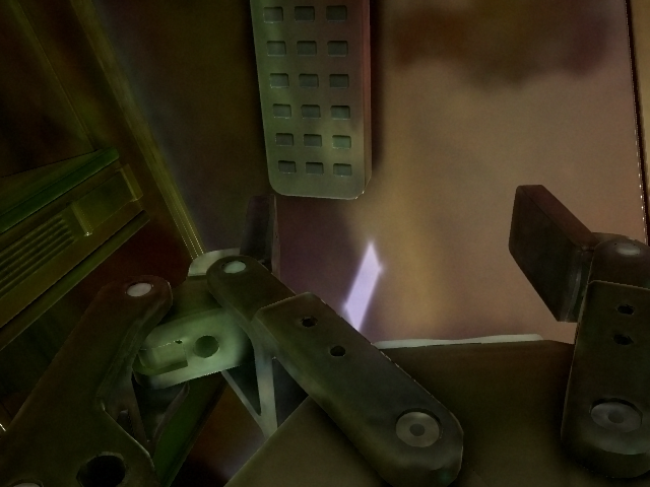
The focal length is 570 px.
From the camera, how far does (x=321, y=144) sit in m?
0.249

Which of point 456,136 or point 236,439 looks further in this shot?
point 236,439

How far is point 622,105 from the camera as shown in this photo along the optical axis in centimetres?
22.9

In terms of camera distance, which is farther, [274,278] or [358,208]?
[358,208]

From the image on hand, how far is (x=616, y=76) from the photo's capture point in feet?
0.737

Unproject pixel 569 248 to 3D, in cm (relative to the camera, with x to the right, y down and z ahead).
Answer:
(5.6, 0.1, 13.0)

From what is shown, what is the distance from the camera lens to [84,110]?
0.955ft

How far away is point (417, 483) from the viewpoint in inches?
2.70

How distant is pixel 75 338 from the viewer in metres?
0.098

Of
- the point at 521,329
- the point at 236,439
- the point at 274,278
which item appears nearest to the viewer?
the point at 274,278

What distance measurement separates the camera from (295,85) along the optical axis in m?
0.239

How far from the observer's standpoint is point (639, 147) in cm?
23.7

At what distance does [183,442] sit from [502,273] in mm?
196

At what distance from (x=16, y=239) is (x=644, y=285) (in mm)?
227

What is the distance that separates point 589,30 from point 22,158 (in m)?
0.286

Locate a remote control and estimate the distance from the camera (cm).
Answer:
(329, 152), 25.0 cm

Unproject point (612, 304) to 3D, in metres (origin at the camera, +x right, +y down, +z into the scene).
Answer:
(0.048, 0.010, 0.096)

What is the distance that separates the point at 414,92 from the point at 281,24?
0.210 feet
